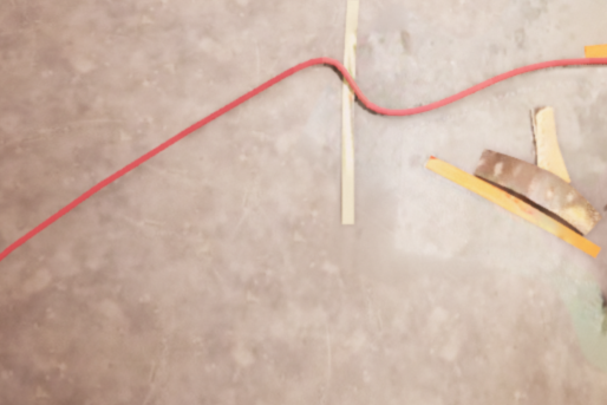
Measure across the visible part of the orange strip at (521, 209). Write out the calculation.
Physical size ≈ 30.7 cm
Edges: (428, 160), (599, 251)
Size in the image = √((599 − 428)² + (251 − 160)²) = 194 px
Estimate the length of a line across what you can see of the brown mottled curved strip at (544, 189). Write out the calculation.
Physical size ≈ 21.3 cm
Edges: (481, 155), (599, 220)
Size in the image = √((599 − 481)² + (220 − 155)²) = 135 px
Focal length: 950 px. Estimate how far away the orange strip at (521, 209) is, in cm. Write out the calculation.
Depth = focal length × physical size / size in the image = 950 × 30.7 / 194 = 150.3 cm
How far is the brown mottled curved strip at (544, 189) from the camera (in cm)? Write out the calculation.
Depth = focal length × physical size / size in the image = 950 × 21.3 / 135 = 149.9 cm
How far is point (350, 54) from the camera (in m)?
1.58
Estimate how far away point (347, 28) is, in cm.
159.0
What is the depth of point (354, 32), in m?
1.59
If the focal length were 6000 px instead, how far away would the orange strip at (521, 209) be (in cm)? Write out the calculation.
Depth = focal length × physical size / size in the image = 6000 × 30.7 / 194 = 949.5 cm
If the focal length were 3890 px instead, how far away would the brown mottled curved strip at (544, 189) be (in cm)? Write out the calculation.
Depth = focal length × physical size / size in the image = 3890 × 21.3 / 135 = 613.8 cm
